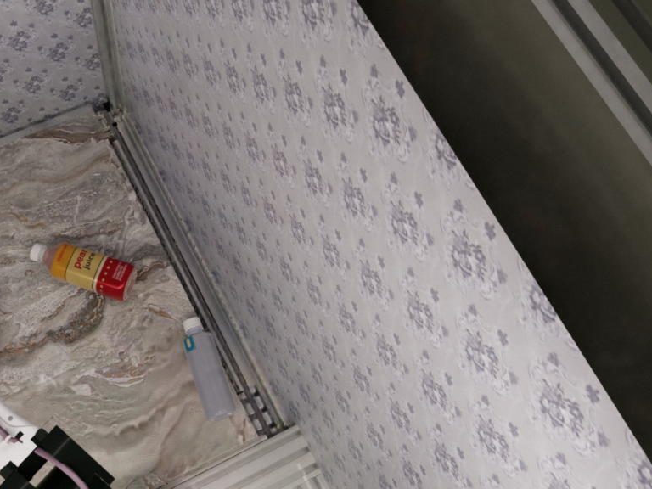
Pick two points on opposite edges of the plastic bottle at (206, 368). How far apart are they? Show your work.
True size ≈ 16.0 cm
Opposite edges: (193, 327), (223, 418)
Size in the image = sqrt((223 - 193)^2 + (418 - 327)^2) = 96 px
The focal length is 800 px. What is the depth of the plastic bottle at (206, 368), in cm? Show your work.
Depth = focal length * true size / size in the image = 800 * 16.0 / 96 = 133.3 cm
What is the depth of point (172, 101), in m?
1.23
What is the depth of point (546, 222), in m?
0.69
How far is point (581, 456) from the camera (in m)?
0.52
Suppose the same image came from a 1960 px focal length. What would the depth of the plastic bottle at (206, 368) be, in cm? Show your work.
Depth = focal length * true size / size in the image = 1960 * 16.0 / 96 = 326.7 cm
